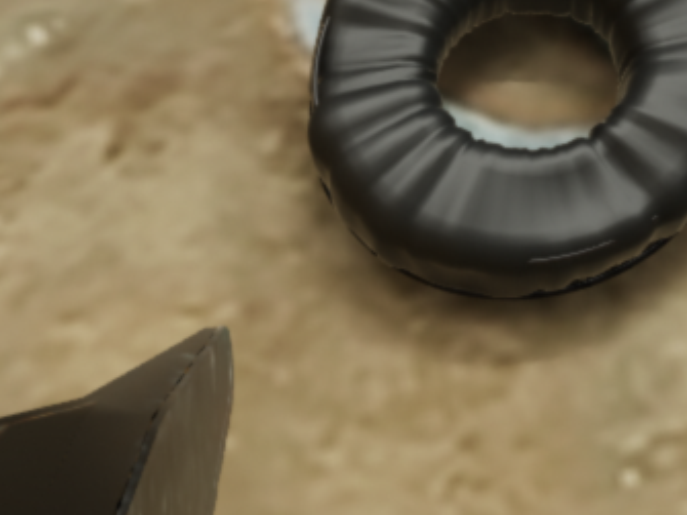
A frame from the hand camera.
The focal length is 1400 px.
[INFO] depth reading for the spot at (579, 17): 27.1 centimeters
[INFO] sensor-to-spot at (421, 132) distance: 24.9 centimeters
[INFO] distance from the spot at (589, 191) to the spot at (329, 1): 6.1 centimeters
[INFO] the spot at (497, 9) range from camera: 27.1 centimeters
